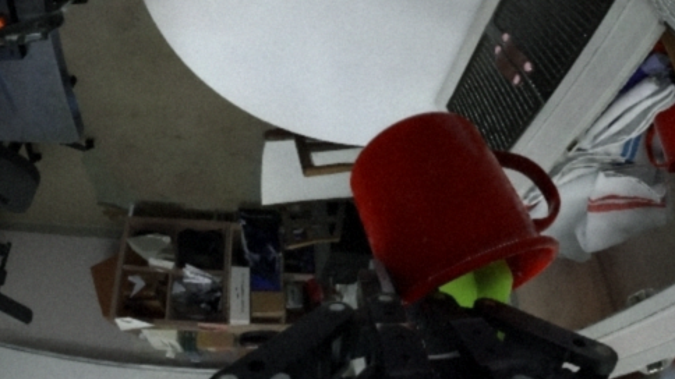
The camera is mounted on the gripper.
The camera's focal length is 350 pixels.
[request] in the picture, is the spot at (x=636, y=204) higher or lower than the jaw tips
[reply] higher
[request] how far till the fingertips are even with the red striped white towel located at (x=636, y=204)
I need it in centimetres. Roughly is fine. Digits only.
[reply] 17
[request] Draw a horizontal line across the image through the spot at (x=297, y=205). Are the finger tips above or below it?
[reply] below
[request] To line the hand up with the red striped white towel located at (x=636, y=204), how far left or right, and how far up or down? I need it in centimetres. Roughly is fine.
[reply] right 40 / up 0
